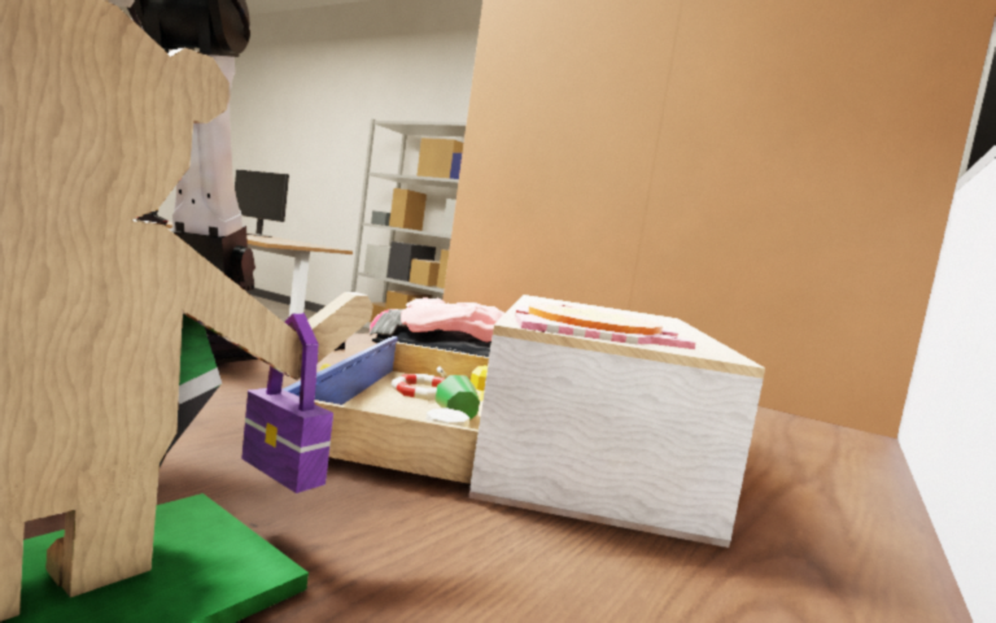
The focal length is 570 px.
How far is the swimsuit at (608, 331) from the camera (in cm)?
44.7
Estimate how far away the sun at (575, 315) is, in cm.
45.8
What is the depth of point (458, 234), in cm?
118.4
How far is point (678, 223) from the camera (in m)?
0.969
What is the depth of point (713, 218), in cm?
94.2
